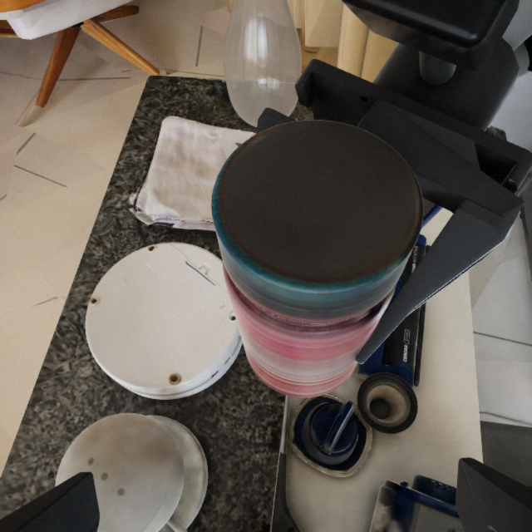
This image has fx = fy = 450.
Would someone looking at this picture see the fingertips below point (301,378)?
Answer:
Yes.
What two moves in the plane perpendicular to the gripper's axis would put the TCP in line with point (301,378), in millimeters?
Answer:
The sideways and vertical offset from the gripper's axis to point (301,378) is 13 millimeters right and 22 millimeters down.
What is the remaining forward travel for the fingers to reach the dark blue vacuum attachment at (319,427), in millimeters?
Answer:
Approximately 349 millimeters.
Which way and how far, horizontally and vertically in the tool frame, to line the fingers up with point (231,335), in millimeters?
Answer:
To center point (231,335) on the tool axis, the gripper moves 36 millimeters left and 94 millimeters down.
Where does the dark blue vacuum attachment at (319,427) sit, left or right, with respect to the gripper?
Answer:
Right, no doubt.
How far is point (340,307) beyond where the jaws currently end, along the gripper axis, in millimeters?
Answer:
33 millimeters forward.
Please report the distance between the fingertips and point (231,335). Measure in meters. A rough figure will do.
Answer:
Estimated at 0.32 meters.
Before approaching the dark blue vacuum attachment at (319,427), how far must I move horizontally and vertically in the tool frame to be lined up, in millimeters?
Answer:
Move 57 millimeters right and 227 millimeters down.
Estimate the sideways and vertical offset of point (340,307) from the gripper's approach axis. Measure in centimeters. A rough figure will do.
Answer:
The gripper should go 2 centimeters right and 3 centimeters up.
